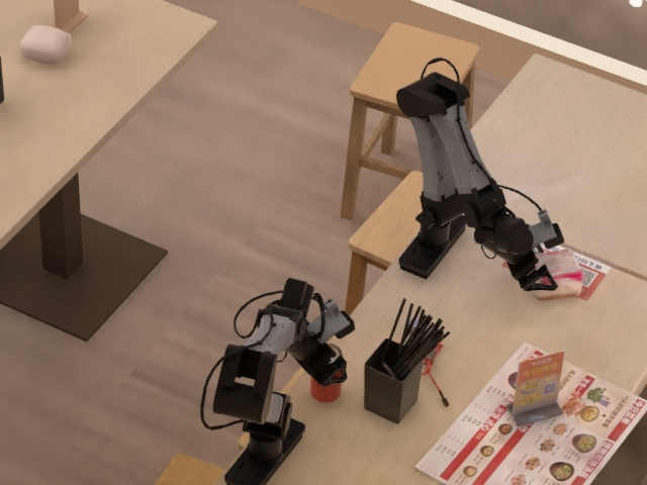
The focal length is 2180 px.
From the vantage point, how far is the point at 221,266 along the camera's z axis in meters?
5.67

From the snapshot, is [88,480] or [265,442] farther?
[88,480]

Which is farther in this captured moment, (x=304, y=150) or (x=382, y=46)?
(x=304, y=150)

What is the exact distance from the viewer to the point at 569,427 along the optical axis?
4.30 metres

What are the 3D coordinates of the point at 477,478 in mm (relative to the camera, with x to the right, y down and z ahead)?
(297, 455, 4194)

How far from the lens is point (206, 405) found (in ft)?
17.44

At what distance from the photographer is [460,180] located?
4410mm

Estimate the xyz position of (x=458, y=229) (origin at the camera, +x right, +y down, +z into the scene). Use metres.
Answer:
(0.289, -0.027, 4.664)

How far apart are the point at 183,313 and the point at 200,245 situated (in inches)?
10.16

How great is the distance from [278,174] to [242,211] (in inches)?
7.15

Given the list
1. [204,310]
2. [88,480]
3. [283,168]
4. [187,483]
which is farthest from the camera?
[283,168]

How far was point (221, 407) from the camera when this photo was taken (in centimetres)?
385.3

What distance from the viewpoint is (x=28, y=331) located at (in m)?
5.48

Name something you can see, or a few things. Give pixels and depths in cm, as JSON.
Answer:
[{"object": "black chopstick holder", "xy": [386, 394], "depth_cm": 424.8}, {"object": "orange sign stand", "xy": [538, 392], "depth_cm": 429.2}]

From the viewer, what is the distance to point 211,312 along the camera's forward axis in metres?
5.55

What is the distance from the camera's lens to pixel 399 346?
4.26m

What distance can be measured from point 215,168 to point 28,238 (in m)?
0.57

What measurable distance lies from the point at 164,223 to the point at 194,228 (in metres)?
0.08
